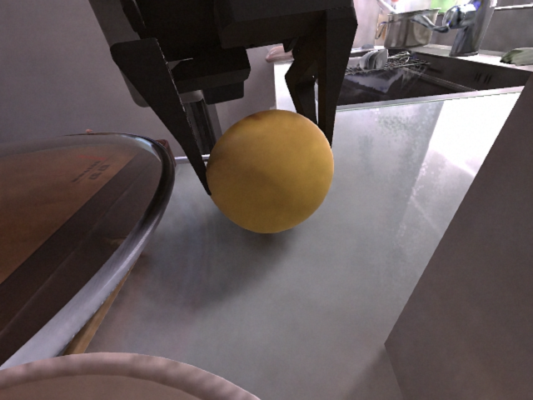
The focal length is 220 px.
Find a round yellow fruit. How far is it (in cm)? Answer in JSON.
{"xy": [289, 164], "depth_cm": 10.5}
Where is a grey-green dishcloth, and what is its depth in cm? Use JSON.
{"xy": [523, 56], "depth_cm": 43.5}
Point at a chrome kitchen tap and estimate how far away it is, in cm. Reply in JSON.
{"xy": [456, 17], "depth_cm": 51.3}
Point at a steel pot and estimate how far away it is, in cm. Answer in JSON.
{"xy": [415, 37], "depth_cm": 73.9}
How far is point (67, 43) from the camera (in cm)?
96.2
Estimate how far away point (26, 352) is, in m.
0.07
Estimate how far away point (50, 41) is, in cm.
95.8
